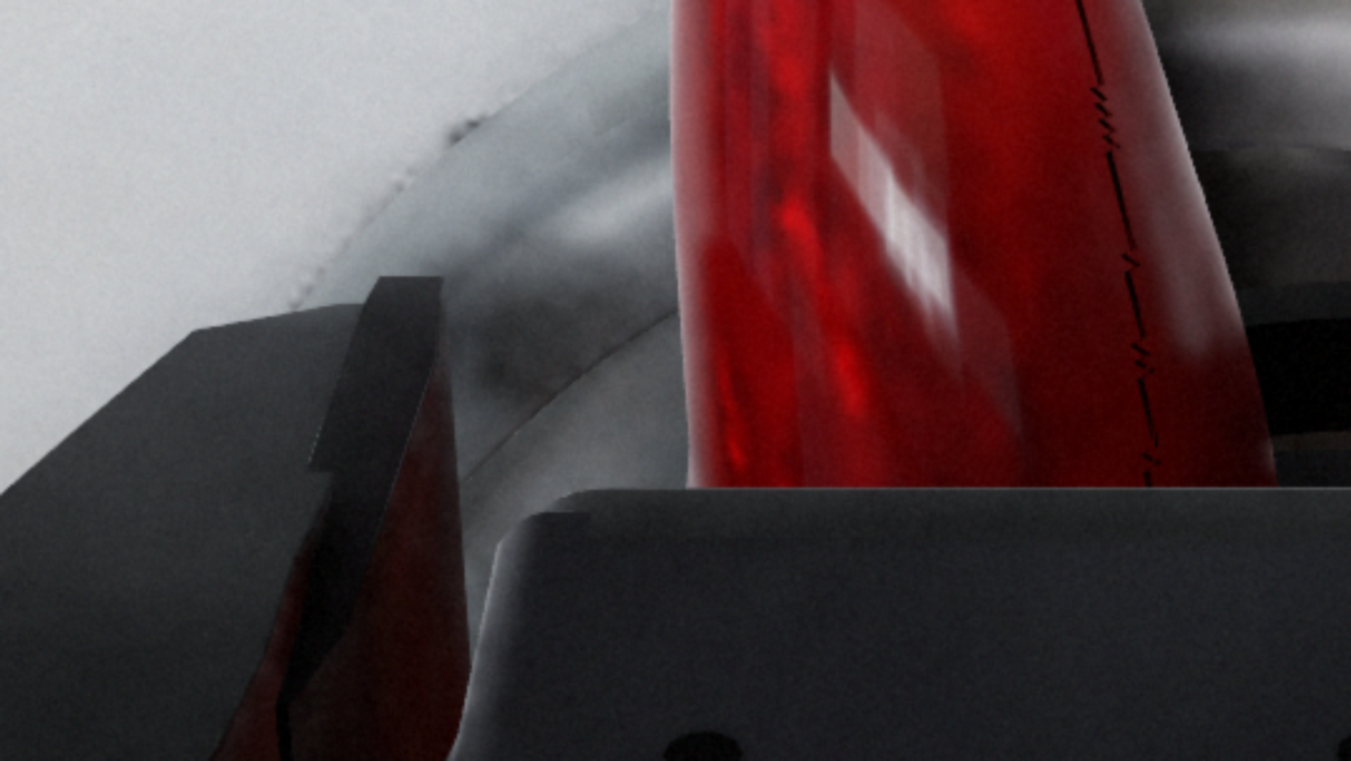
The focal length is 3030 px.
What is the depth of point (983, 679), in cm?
7.5
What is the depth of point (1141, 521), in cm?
8.1
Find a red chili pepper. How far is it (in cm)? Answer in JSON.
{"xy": [905, 8], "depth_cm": 13.0}
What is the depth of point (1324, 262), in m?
0.171
